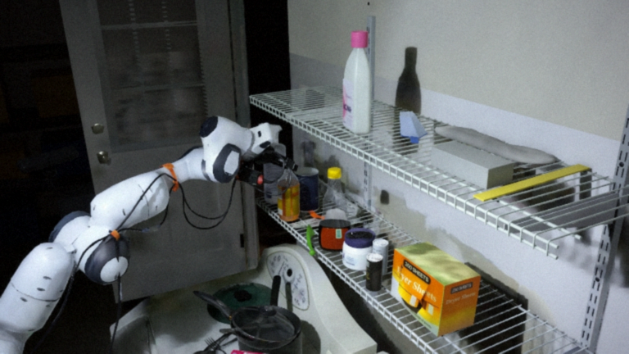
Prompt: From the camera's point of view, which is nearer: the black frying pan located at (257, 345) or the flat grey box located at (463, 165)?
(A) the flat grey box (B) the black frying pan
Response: A

